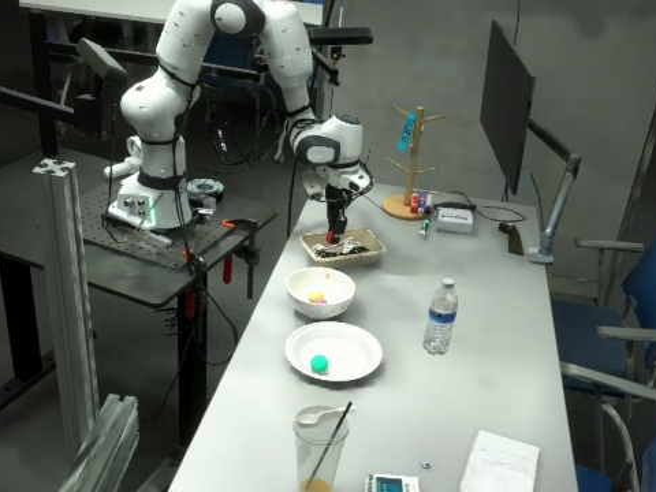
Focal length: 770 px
Could you work out the distance between the spot at pixel [591, 96] and the white box at [453, 223]?
1.01 m.
farther from camera: the white box at [453, 223] or the plastic cup at [321, 479]?
The white box.
Do you think the spot at pixel [525, 107] or the spot at pixel [574, 257] is closer to the camera?
The spot at pixel [525, 107].
how far the plastic cup at [321, 479] from the white bowl at [338, 299]
0.69 m.
I need to know: is the white bowl at [338, 299] over 3 m from the camera? Return a boolean.
False
distance camera the spot at pixel [591, 96]
2.98 m.
How far off is the spot at pixel [566, 325] from whoever took this picture?
2.55 m.
